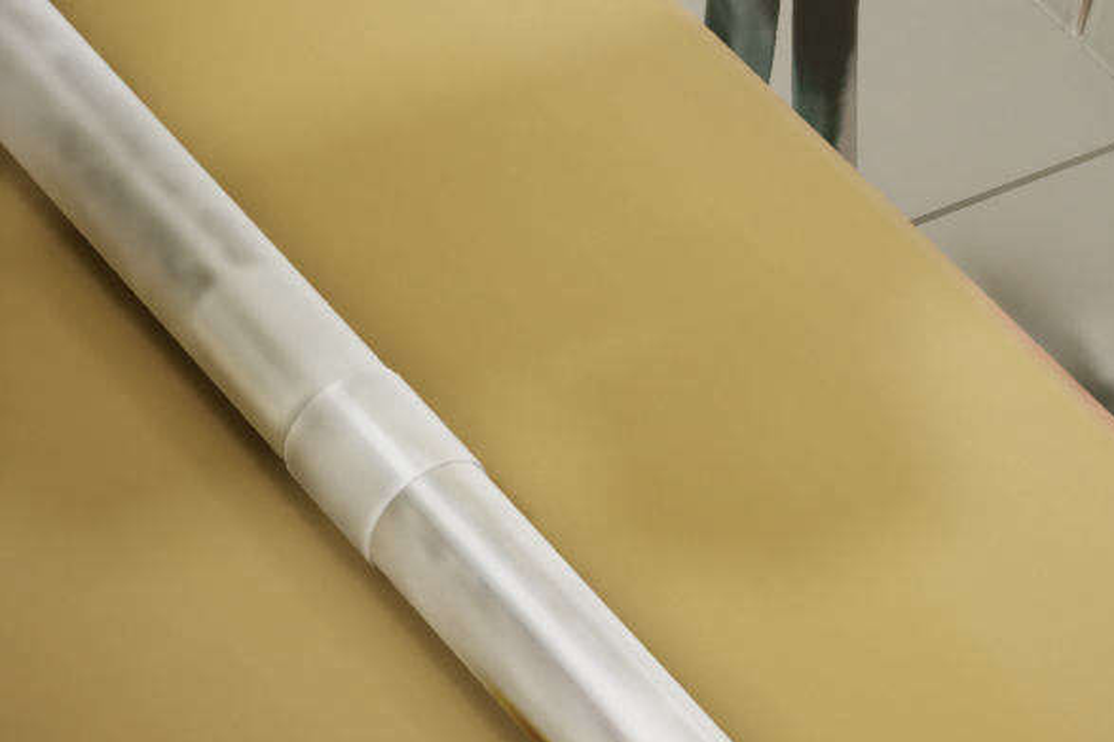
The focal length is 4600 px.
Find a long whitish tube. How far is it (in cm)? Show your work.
Position in the image: (429, 549)
Endpoints: (309, 493), (417, 395)
Span in the image = √((417 − 309)² + (493 − 395)²) = 146 px
Actual span ≈ 1.6 cm
Depth = focal length × actual span / span in the image = 4600 × 1.6 / 146 = 50.4 cm
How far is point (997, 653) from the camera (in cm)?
49.9
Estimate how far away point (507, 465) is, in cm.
50.7
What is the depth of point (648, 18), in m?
0.568
